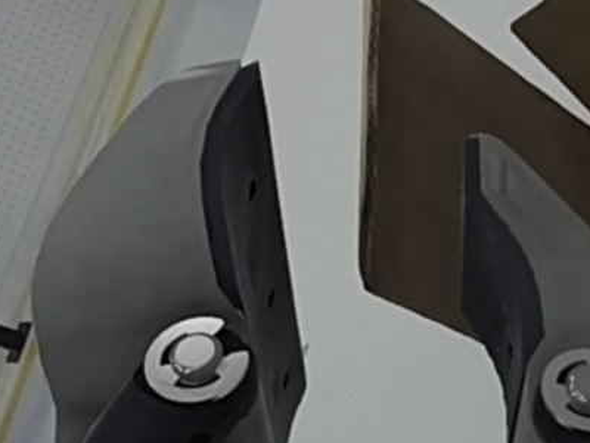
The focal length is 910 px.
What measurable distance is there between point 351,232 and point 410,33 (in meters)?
0.277

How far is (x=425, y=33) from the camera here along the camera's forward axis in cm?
18.5

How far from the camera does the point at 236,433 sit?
0.081 m

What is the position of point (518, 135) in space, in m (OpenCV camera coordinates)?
(0.048, -0.019, 0.192)

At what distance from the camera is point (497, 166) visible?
0.364 ft

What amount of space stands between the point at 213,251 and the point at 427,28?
116mm

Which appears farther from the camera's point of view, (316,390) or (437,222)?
(316,390)

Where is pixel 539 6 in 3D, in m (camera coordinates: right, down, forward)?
(0.055, -0.049, 0.200)

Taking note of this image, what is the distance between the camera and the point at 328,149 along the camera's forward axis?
0.508 meters

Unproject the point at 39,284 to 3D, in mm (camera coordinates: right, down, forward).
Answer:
(-23, 6, 85)

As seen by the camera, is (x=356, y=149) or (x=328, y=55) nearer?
(x=356, y=149)

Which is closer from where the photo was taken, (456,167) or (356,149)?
(456,167)

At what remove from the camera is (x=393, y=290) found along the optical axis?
0.142 meters

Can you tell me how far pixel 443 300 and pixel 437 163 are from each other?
30mm

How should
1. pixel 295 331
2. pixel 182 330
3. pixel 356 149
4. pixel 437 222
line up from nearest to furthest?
pixel 182 330 → pixel 295 331 → pixel 437 222 → pixel 356 149

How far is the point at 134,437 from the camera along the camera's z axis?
7.3 cm

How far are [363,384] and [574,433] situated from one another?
0.324m

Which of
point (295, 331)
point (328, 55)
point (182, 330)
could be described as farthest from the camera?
point (328, 55)

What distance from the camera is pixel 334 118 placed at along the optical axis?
1.696ft

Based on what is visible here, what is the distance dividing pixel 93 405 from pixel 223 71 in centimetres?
3.6

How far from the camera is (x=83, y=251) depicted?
84 mm

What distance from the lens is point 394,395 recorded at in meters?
0.378
